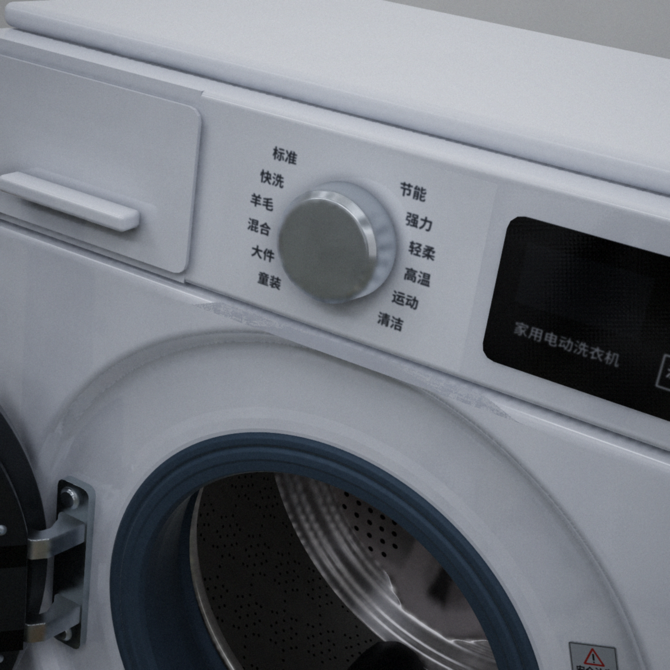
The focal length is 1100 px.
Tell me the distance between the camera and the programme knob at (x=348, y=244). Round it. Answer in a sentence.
The range from the camera to the programme knob at (x=348, y=244) is 58 cm.
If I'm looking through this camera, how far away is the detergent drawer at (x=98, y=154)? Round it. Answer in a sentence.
Looking through the camera, the detergent drawer at (x=98, y=154) is about 67 cm away.
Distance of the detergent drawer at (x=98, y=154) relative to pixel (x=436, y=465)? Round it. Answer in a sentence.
The detergent drawer at (x=98, y=154) lies at a distance from pixel (x=436, y=465) of about 28 cm.
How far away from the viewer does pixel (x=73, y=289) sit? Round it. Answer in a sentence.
Pixel (x=73, y=289) has a depth from the camera of 72 cm.
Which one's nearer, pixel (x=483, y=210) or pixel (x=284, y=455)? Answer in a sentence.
Comparing pixel (x=483, y=210) with pixel (x=284, y=455), the nearer to the camera is pixel (x=483, y=210).
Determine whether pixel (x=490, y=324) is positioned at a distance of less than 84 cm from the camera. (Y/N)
Y
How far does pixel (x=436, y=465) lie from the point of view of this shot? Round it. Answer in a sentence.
From where the picture was taken, pixel (x=436, y=465) is about 64 cm away.
